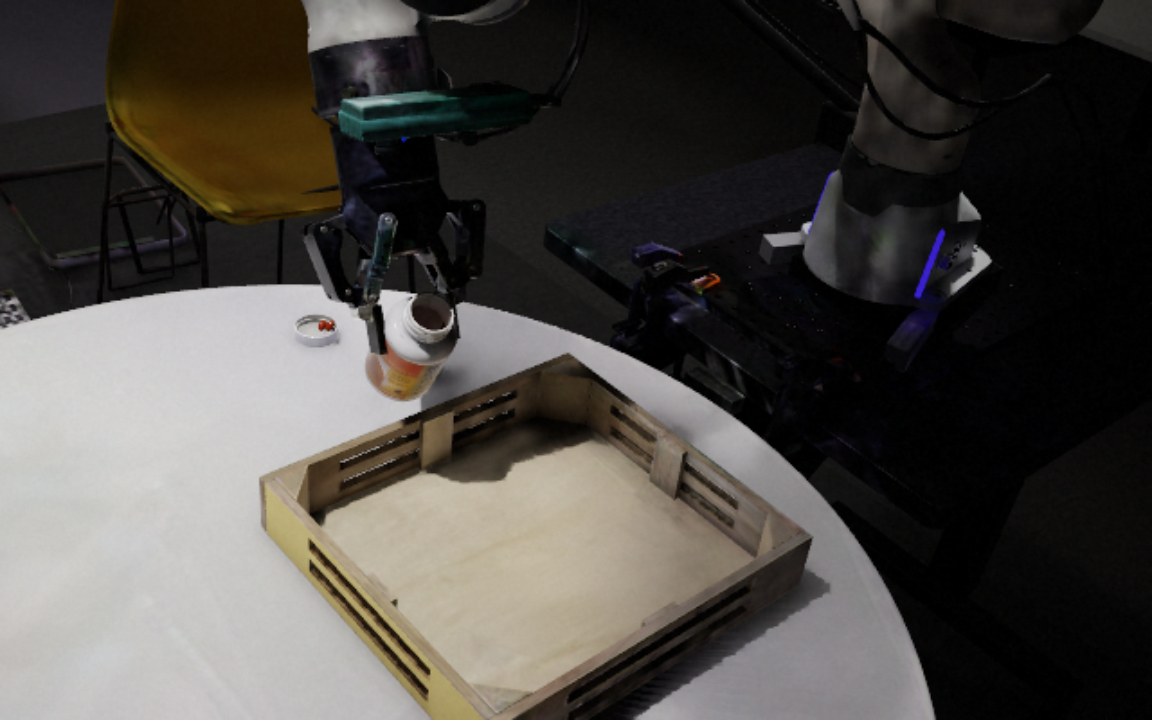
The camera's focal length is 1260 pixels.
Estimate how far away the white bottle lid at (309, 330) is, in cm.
114.5
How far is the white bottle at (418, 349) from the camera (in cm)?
93.5
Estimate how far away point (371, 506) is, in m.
0.97
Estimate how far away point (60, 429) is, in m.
1.01
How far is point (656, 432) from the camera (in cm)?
101.7
